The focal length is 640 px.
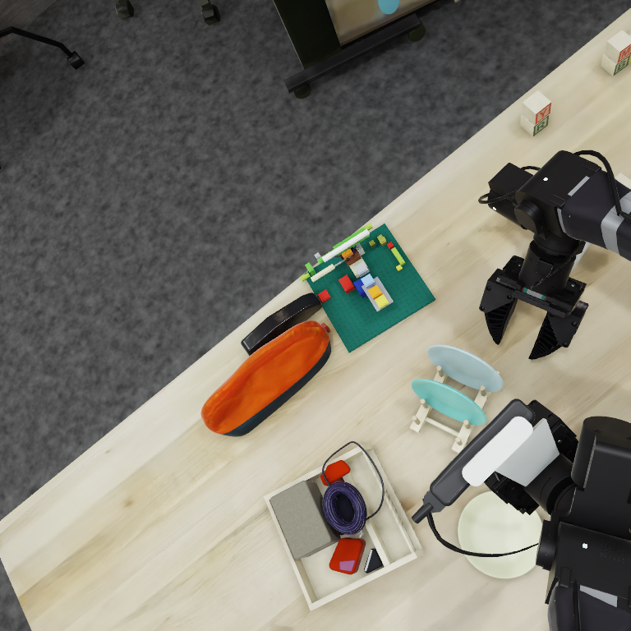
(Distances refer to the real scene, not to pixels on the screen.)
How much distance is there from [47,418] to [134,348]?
0.38m

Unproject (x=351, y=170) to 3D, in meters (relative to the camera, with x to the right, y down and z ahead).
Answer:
(0.117, -0.474, 2.087)

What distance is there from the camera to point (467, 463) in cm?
59.9

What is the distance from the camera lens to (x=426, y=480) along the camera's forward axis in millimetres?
929

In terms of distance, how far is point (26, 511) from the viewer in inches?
43.00

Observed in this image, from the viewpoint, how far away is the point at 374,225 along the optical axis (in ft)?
3.51

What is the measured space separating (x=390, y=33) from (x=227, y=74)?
621 mm

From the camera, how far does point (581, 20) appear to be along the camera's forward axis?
2017 millimetres

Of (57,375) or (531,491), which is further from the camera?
(57,375)

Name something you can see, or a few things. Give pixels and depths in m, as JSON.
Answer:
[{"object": "green toy brick baseplate", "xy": [356, 278], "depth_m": 1.045}, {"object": "light blue plate", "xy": [466, 373], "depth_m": 0.923}, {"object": "wooden dish rack", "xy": [423, 415], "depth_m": 0.940}]

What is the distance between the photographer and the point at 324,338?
38.78 inches

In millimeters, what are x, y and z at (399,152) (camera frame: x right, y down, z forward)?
(272, -526, 2058)

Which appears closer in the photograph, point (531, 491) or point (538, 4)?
point (531, 491)

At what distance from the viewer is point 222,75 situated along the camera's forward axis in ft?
7.71

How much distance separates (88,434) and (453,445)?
1.50 metres

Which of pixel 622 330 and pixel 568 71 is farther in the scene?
pixel 568 71

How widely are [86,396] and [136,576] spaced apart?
1214mm

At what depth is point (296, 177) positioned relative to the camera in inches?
84.15
